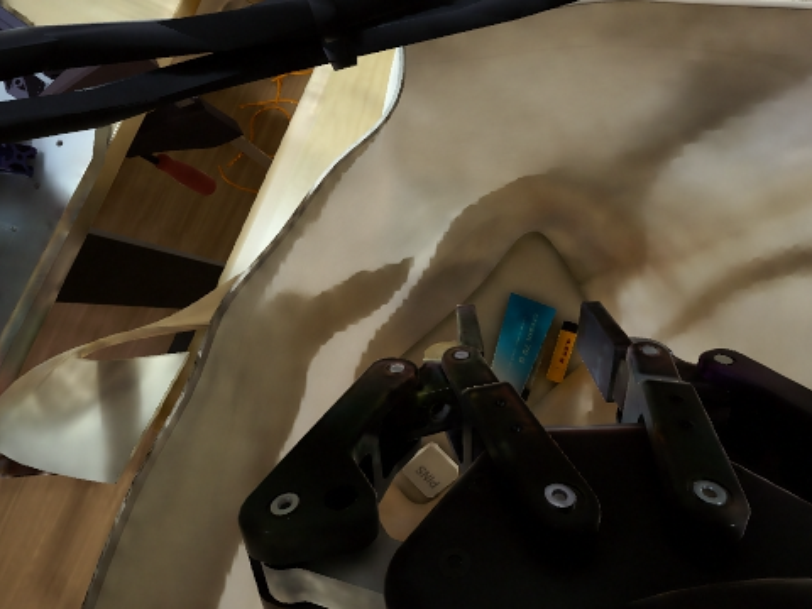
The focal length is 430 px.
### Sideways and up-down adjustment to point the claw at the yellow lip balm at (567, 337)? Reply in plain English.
You'd go 0.087 metres to the right and 0.124 metres down.

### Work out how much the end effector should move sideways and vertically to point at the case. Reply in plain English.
Jog 0.056 metres to the left and 0.239 metres down.

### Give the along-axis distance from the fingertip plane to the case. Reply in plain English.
Roughly 0.157 metres.

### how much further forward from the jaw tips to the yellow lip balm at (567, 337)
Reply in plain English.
Still 0.219 metres.

